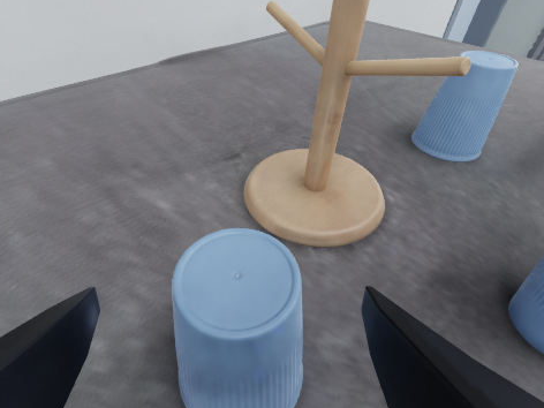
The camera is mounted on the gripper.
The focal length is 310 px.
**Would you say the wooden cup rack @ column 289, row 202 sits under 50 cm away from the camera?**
yep

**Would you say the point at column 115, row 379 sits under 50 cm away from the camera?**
yep

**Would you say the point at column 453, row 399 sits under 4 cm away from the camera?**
nope

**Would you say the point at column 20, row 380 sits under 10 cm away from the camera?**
yep

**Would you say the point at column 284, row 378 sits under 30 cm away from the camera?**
yep

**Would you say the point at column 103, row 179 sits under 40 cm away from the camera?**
yep

